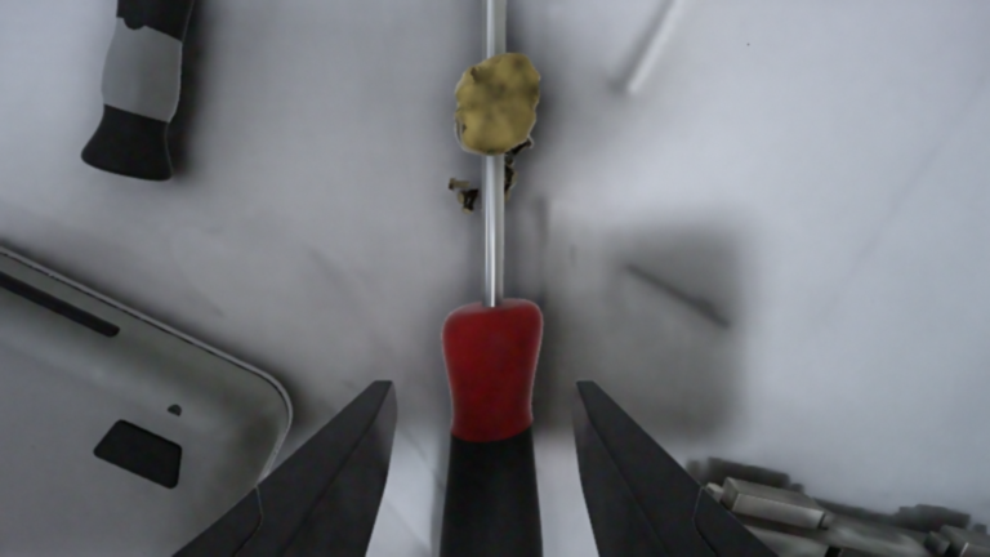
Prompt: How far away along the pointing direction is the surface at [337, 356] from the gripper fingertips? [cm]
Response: 2.4 centimetres.

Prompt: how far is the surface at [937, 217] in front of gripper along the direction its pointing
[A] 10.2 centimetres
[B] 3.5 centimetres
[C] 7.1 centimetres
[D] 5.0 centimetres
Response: [B] 3.5 centimetres

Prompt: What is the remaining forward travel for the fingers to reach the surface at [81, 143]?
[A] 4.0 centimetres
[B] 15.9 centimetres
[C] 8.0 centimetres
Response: [A] 4.0 centimetres

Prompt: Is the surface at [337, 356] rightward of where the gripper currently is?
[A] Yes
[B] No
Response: [B] No

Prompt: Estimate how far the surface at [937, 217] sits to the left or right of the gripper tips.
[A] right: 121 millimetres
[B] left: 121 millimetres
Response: [A] right: 121 millimetres

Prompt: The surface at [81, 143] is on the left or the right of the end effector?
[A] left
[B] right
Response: [A] left

